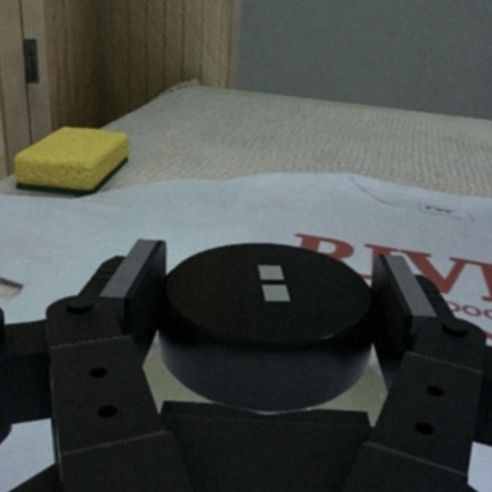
Prompt: How far left or right should I steer the arm to line up with the yellow sponge at (66,158)? Tell me briefly.
Response: Close to 0.170 m to the left.

Prompt: what is distance of the yellow sponge at (66,158) to the camera
Answer in a sentence.
Response: The camera is 0.465 m from the yellow sponge at (66,158).

